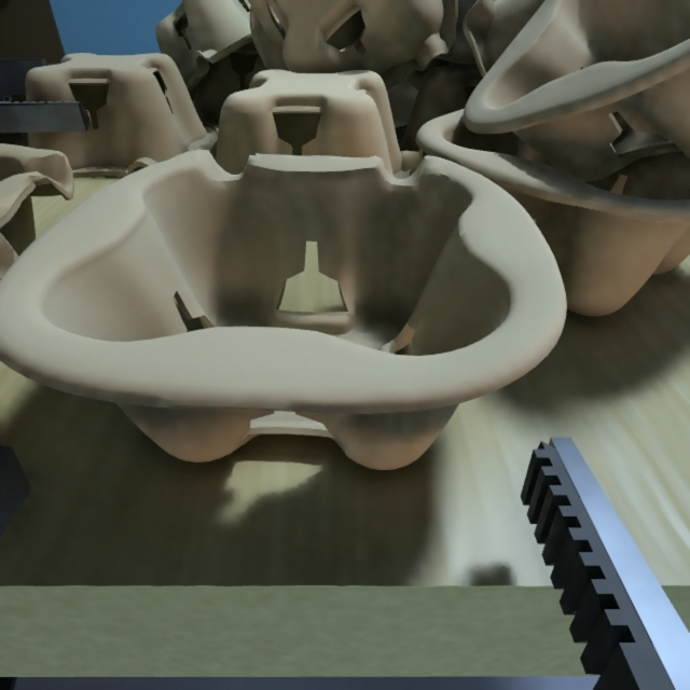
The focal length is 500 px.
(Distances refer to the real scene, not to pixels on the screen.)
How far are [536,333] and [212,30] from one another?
321 millimetres

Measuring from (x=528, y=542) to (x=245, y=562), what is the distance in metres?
0.06

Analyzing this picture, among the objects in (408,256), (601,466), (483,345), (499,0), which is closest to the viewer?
(483,345)

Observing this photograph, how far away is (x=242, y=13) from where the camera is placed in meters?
0.33

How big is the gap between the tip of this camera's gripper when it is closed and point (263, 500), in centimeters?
2.4

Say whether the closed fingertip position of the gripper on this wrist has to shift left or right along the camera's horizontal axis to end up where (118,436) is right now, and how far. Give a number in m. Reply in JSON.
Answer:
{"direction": "left", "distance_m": 0.044}

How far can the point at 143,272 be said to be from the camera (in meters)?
0.11

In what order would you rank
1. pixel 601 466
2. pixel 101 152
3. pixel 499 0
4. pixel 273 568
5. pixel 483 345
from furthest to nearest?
pixel 101 152 > pixel 499 0 > pixel 601 466 > pixel 273 568 > pixel 483 345

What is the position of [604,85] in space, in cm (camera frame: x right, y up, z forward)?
(6.4, 6.4, 12.4)

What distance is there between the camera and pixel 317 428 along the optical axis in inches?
4.65

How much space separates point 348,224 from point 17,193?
86 millimetres

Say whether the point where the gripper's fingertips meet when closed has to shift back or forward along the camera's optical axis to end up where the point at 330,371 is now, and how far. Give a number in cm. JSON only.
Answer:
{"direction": "back", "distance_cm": 1.8}

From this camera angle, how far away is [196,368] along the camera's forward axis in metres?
0.07

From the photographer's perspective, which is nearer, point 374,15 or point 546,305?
point 546,305

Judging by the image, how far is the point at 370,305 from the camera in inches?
6.34

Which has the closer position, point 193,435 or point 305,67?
point 193,435

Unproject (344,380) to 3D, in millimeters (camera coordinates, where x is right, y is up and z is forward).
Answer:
(0, -5, 72)

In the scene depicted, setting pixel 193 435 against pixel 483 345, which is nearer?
pixel 483 345

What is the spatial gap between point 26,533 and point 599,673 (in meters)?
0.11

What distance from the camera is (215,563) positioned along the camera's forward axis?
100 mm

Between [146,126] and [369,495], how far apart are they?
0.24m

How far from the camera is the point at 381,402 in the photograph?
0.07 meters

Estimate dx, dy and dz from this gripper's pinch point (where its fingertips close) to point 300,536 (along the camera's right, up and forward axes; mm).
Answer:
(3, -18, 13)

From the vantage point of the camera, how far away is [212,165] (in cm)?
15.3

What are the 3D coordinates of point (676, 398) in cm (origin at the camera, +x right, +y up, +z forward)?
(9.0, -1.5, 13.7)

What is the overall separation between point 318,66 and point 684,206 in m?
0.19

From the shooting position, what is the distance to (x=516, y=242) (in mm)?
106
